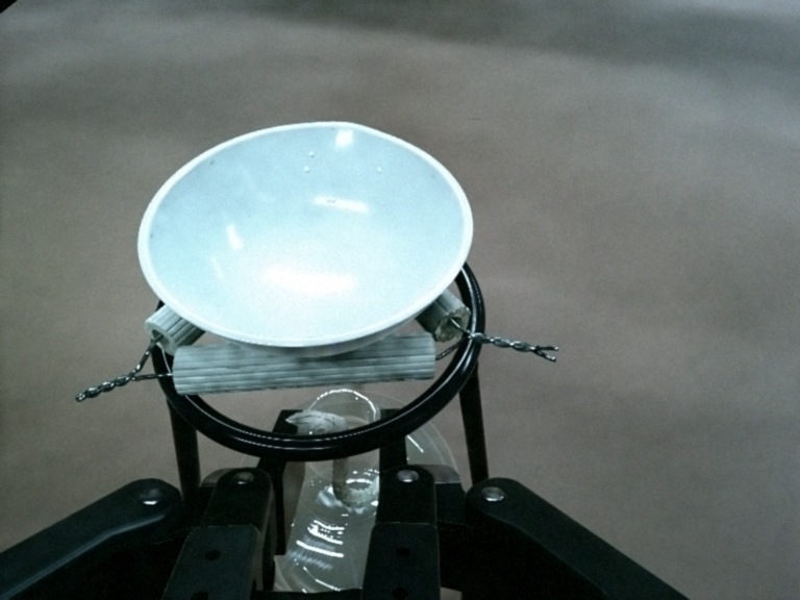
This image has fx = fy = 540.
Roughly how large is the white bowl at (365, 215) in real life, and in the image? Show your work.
True size ≈ 6.5 cm
Opposite edges: (137, 239), (471, 239)
Size in pixels = 471 - 137 = 334 px
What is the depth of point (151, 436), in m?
0.246
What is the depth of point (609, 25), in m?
0.608
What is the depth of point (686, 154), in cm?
42.4
